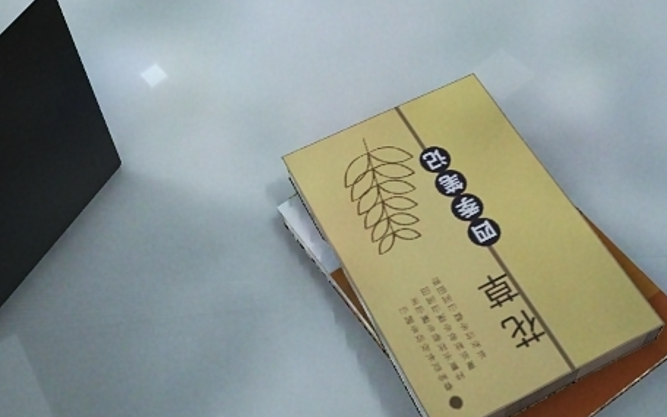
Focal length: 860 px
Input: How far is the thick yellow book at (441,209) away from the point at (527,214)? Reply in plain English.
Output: They're about 5.1 cm apart.
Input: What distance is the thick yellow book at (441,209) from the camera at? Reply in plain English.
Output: The camera is 51.8 cm from the thick yellow book at (441,209).
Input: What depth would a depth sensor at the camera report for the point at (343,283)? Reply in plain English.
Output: 53.4 cm from the camera.
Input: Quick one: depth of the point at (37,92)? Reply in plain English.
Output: The depth is 48.5 cm.
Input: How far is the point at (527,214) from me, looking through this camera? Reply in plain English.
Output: Depth: 51.3 cm.
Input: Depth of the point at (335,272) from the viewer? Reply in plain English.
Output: The point at (335,272) sits about 53.8 cm away.
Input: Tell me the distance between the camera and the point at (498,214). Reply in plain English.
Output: It's roughly 51.4 cm from the lens.
